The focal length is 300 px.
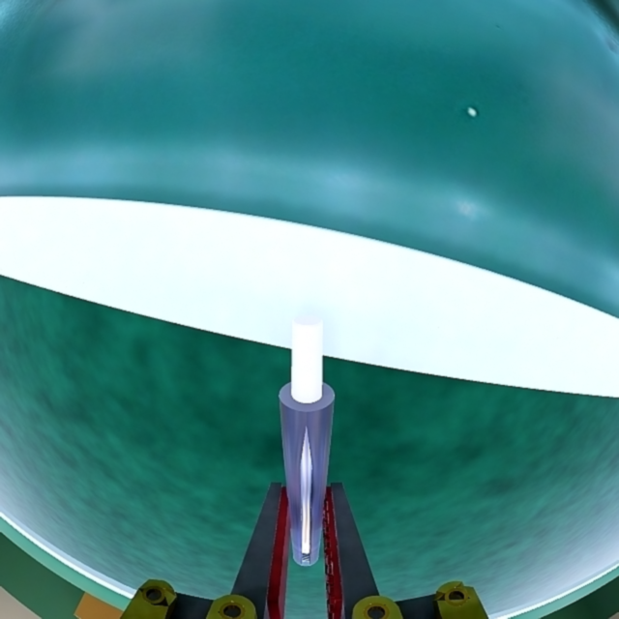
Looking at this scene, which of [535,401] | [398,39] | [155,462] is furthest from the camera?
[155,462]

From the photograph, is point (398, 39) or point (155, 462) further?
point (155, 462)

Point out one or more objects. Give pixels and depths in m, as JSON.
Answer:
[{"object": "clear tube", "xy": [312, 442], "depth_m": 0.082}]

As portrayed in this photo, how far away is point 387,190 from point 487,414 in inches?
4.71

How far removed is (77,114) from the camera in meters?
0.092

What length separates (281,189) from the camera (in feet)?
0.334

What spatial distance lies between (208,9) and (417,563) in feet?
1.246

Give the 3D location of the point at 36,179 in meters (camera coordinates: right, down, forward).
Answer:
(-0.140, -0.067, 0.101)

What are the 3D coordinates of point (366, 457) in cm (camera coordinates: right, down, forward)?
(2.9, 7.6, 14.2)

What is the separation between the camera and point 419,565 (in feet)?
0.605

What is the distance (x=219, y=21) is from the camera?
8.0cm

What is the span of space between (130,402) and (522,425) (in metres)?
0.218

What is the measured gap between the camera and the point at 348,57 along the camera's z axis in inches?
3.33

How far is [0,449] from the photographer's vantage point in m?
0.189

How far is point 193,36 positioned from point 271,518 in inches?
7.26

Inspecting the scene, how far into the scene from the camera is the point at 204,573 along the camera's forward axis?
0.208 metres

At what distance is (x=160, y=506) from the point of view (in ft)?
0.562

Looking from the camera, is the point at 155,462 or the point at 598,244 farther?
the point at 155,462
